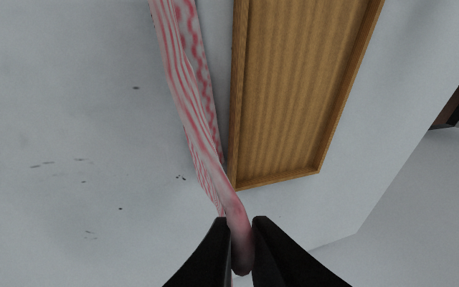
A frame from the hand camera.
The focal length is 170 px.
Operator: I want to know the distance between the gripper fingertips and the wooden tray at pixel column 342, row 97. [mm] Reply in plain English.
Robot: 302mm.
